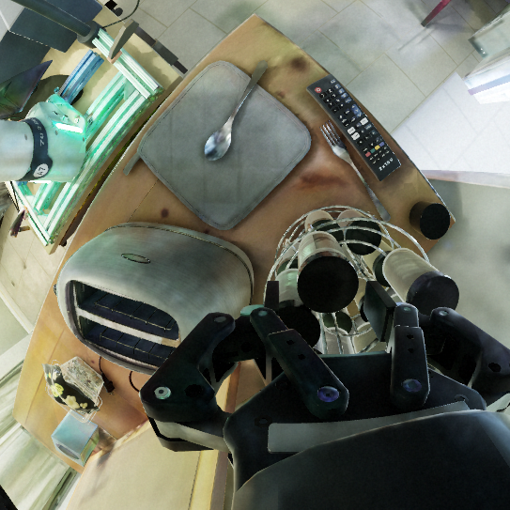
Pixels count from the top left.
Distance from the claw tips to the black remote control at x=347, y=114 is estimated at eleven inches.
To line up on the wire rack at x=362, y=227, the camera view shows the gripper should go up.
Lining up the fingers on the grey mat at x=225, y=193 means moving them four inches to the left and one inch up.
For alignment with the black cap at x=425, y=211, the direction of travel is right.
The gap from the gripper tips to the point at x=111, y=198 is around seventeen inches.
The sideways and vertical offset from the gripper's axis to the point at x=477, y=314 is nine inches to the right and three inches down.
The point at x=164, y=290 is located seven inches from the end effector's fingertips.
